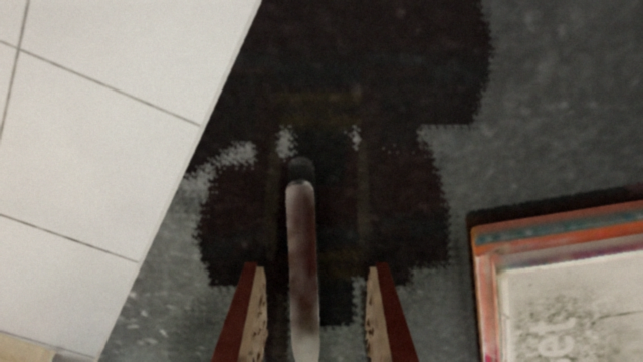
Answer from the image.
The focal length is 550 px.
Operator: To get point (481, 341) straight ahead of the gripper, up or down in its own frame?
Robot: Down
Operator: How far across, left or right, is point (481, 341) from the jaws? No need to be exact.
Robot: 2 inches right
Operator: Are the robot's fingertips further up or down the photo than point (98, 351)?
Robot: Up
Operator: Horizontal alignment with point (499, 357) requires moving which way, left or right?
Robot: Right
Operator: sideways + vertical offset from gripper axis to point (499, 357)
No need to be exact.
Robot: 2 inches right, then 1 inch down
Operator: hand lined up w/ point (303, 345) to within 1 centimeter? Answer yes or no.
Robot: No
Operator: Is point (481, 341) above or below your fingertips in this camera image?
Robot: Below
